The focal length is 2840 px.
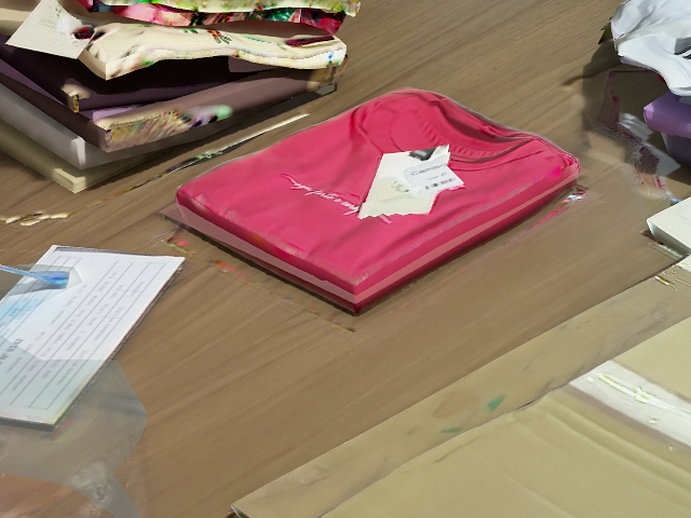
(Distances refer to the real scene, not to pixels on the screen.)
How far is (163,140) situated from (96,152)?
5.9 centimetres

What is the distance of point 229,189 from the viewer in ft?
6.506

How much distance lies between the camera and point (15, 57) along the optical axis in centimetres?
207.5

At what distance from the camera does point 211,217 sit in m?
1.970

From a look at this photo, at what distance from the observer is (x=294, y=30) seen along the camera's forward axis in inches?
84.24

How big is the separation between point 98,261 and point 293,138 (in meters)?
0.179

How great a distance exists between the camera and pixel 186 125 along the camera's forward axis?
206.7 centimetres

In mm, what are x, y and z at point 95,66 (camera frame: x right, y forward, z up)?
(-177, 2016, 137)

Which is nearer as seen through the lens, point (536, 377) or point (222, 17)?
point (536, 377)

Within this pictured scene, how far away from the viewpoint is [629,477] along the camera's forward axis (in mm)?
1664

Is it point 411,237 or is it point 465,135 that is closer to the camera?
point 411,237

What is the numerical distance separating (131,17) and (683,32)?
0.393m

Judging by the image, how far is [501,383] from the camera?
1.776 meters

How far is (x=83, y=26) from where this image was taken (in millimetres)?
2029

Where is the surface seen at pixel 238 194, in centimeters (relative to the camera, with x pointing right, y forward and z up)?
(-7.5, 197.6, 4.5)

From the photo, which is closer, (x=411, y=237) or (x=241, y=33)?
(x=411, y=237)

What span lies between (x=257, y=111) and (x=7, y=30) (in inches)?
7.78
